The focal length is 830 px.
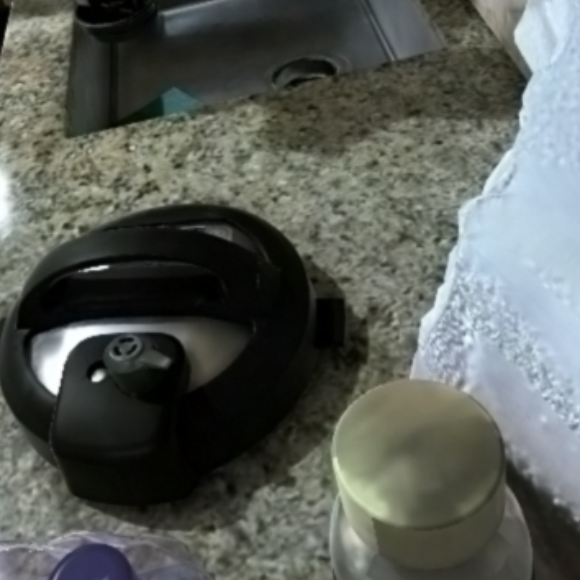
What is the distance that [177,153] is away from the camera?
0.758 meters

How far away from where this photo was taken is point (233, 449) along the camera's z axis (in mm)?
520

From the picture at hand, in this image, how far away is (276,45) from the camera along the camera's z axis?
116.7 centimetres

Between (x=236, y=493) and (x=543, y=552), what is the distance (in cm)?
18.1

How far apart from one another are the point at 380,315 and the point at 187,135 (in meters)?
0.295

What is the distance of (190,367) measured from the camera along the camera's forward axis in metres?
0.524

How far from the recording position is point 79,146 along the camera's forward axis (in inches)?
31.18

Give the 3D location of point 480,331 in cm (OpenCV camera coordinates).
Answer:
(9.0, 1.8, 41.2)

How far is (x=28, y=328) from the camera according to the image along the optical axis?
1.854 feet

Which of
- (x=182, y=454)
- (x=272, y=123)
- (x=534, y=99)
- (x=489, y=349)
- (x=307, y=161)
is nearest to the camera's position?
(x=534, y=99)

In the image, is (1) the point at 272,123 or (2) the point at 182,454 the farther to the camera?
(1) the point at 272,123

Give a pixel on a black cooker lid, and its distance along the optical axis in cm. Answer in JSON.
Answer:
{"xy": [136, 302], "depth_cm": 54.8}

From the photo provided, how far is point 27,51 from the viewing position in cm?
94.8

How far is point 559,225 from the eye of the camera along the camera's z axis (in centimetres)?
38.6

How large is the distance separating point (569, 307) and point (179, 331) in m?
0.249

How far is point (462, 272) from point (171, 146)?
420 millimetres

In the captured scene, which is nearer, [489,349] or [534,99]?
[534,99]

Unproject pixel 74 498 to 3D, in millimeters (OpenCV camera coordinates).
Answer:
(-136, 129, 530)
